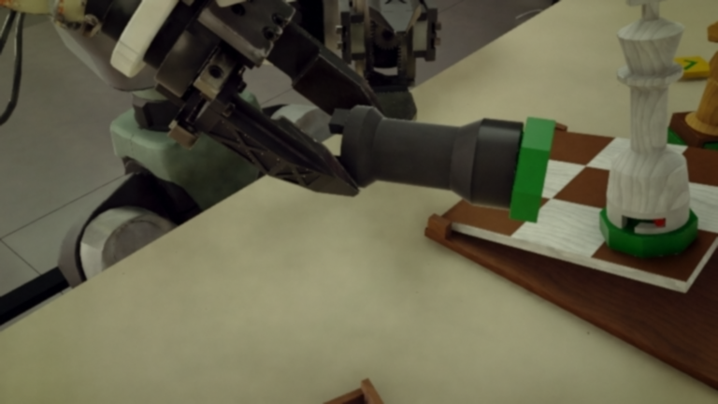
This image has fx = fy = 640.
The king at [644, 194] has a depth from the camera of 13 in.
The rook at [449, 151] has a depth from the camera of 11 in.
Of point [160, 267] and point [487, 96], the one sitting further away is point [487, 96].
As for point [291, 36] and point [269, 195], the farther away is point [269, 195].
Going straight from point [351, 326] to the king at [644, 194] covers 7 in.
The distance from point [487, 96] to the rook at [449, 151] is 12 in.
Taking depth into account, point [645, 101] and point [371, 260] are 7 in apart.
